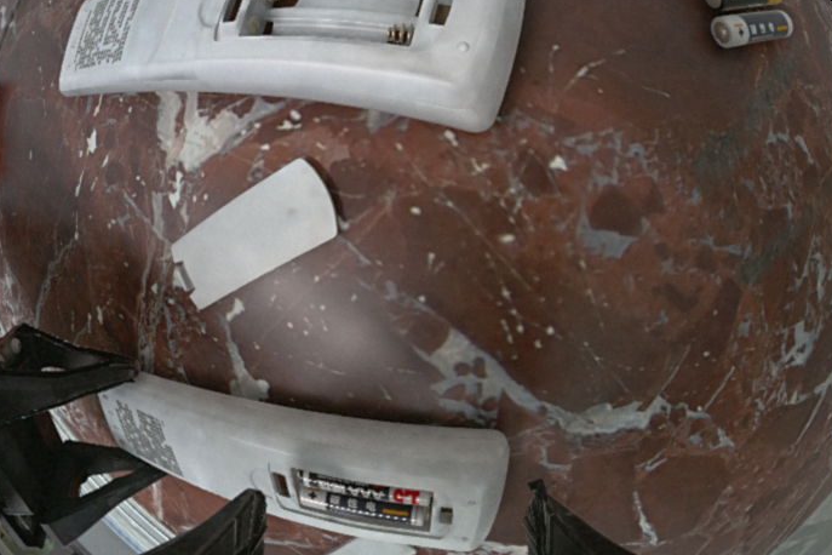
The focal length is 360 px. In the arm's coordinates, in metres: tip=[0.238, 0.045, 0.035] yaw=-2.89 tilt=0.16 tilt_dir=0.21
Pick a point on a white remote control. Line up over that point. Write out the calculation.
White remote control: at (205, 446)
Where the gripper would land: (404, 486)
Gap right in the image ≈ -0.075 m
Gap up in the image ≈ -0.001 m
Image right, in the arm's axes = (cos(yaw), sin(yaw)) = (cos(-2.89), sin(-2.89)) = (-0.969, -0.249)
Image up, in the arm's axes = (-sin(yaw), cos(yaw)) = (0.249, -0.969)
Move = gap right × image right + gap up × image up = -0.075 × (-0.969, -0.249) + (-0.001) × (0.249, -0.969) = (0.072, 0.020) m
Target = tip + move = (0.238, 0.045) + (0.072, 0.020) = (0.310, 0.065) m
Length of the move = √(0.072² + 0.020²) = 0.075 m
Lined up already (within 0.02 m)? 0.075 ≥ 0.02, so no
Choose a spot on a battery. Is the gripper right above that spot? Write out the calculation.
Battery: at (716, 34)
Where the gripper would land: (404, 486)
Gap right in the image ≈ 0.097 m
Gap up in the image ≈ 0.145 m
Image right, in the arm's axes = (cos(yaw), sin(yaw)) = (cos(-2.89), sin(-2.89)) = (-0.969, -0.249)
Image up, in the arm's axes = (-sin(yaw), cos(yaw)) = (0.249, -0.969)
Move = gap right × image right + gap up × image up = 0.097 × (-0.969, -0.249) + 0.145 × (0.249, -0.969) = (-0.058, -0.165) m
Target = tip + move = (0.238, 0.045) + (-0.058, -0.165) = (0.180, -0.120) m
Length of the move = √((-0.058)² + (-0.165)²) = 0.175 m
Lined up (within 0.02 m)? 0.175 ≥ 0.02, so no
